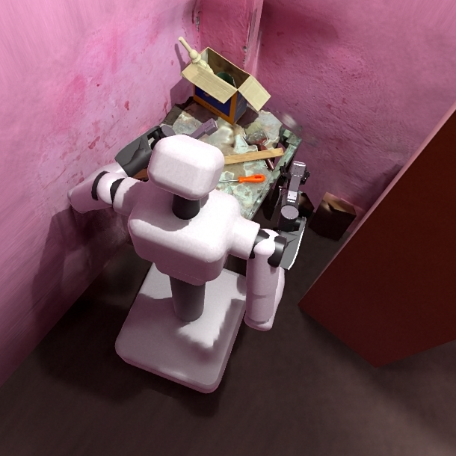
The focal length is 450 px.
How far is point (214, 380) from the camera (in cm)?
188.6
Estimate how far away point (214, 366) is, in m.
1.91
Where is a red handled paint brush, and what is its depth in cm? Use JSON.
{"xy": [257, 140], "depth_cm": 187.9}
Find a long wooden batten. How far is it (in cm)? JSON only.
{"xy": [277, 154], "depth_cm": 184.6}
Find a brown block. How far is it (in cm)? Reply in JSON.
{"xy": [327, 225], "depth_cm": 238.2}
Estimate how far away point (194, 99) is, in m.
1.96
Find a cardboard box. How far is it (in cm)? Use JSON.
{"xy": [211, 90], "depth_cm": 170.6}
